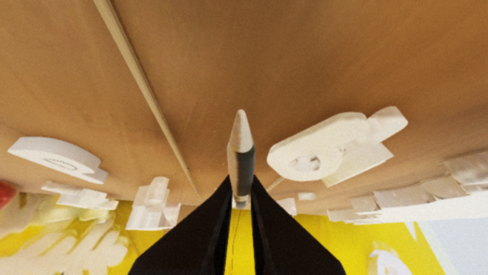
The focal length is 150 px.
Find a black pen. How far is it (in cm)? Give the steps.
Position in the image: (240, 166)
Edge pixels: (228, 159), (255, 159)
Size in pixels = 255 - 228 = 27 px
Actual size: about 1.2 cm
Depth = focal length * actual size / size in pixels = 150 * 1.2 / 27 = 6.7 cm
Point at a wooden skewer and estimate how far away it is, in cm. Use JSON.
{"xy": [125, 49], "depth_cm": 4.7}
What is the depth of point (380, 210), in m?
0.201
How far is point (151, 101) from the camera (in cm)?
6.5
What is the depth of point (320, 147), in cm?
8.0
